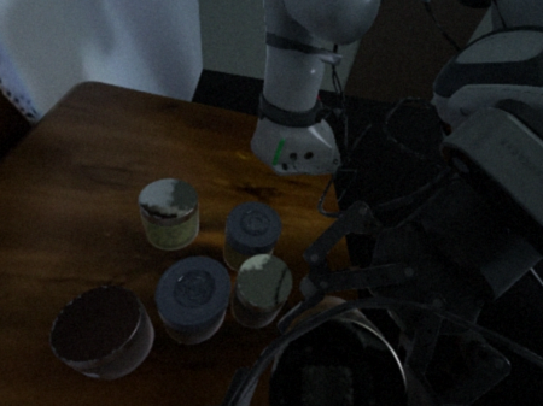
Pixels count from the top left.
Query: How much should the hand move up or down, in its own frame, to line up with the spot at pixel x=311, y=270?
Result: 5.5 centimeters up
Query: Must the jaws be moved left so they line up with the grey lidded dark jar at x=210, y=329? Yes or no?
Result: yes
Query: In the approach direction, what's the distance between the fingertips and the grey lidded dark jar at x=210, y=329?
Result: 16.4 centimeters
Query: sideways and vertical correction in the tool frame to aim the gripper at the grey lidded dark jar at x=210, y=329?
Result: 12.9 centimeters left and 4.5 centimeters down
